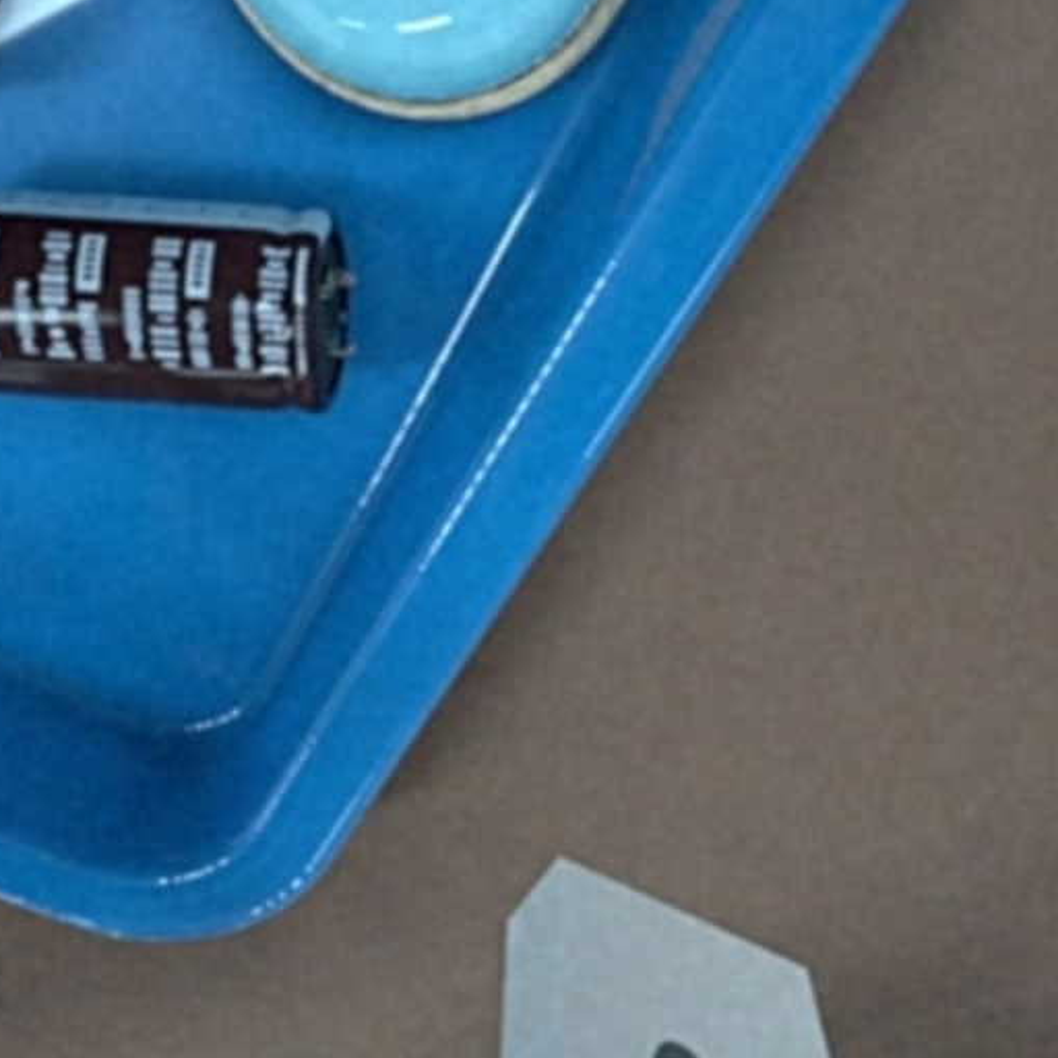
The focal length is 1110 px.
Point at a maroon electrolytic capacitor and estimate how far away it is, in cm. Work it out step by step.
Location: (106, 288)
Edges: (123, 402), (135, 196)
Size in the image = √((135 − 123)² + (402 − 196)²) = 206 px
Real size ≈ 3.1 cm
Depth = focal length × real size ÷ size in the image = 1110 × 3.1 ÷ 206 = 16.7 cm
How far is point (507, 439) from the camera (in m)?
0.171
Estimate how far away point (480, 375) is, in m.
0.187
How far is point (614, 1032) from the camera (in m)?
0.068
